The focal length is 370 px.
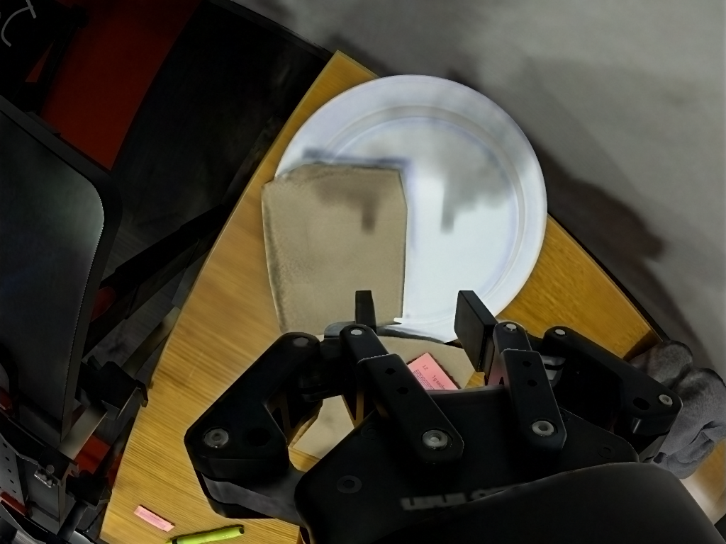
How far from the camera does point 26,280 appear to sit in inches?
5.80

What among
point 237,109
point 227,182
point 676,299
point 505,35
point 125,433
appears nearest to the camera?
point 505,35

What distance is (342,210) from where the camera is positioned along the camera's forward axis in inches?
8.62

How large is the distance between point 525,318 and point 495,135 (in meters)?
0.139

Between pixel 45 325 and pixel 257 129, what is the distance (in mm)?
884

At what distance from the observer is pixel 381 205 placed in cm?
21.7

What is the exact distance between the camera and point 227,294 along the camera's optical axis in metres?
0.250

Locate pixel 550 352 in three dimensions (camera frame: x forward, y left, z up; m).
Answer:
(0.119, -0.067, -0.029)

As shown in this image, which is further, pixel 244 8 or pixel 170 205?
pixel 170 205

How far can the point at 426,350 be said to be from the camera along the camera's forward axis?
265mm

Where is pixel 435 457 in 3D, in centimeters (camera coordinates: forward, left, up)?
(6.6, -1.4, -3.7)

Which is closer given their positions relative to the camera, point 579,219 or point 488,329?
point 488,329

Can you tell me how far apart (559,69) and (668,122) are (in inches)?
4.23

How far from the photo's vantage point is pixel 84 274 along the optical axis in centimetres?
14.8

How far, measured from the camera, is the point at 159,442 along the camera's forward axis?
30.2 centimetres

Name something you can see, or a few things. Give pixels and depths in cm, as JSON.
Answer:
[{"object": "yellow-green pen", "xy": [220, 534], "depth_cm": 34.7}, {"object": "pink rectangle", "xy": [151, 518], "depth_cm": 35.2}]

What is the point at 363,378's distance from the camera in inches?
3.81

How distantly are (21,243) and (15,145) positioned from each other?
53mm
